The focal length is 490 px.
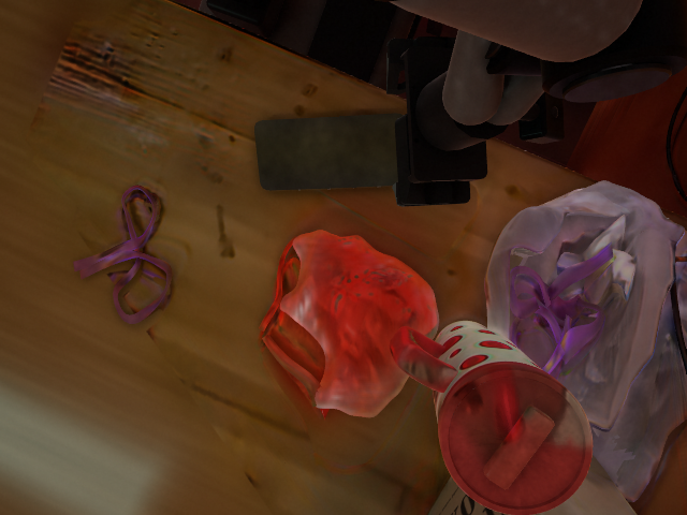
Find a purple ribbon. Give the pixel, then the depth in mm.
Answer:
(111,255), 585 mm

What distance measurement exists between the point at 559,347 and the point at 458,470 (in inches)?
8.78

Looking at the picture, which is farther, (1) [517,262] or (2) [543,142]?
(1) [517,262]

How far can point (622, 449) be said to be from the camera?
18.81 inches

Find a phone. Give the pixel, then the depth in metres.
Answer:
(316,164), 0.548 metres

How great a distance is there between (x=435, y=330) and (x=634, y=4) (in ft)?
1.254

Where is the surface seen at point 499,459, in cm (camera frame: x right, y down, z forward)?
(10.1, 13.1, 31.8)

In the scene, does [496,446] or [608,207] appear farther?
[608,207]

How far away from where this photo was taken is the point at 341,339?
520mm

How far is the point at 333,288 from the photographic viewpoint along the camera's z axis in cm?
52.0

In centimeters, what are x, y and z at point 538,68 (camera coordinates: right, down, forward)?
(11.3, -10.9, 28.2)

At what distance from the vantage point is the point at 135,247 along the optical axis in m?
0.576

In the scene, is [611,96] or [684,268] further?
[684,268]

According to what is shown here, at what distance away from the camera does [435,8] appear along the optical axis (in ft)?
0.476

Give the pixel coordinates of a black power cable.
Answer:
(681, 347)

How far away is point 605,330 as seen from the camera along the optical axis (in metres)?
0.484

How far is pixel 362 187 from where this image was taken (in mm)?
548

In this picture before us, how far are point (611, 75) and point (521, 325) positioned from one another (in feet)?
1.151

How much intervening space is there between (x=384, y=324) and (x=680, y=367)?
0.278 meters

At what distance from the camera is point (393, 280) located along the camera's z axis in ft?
1.679
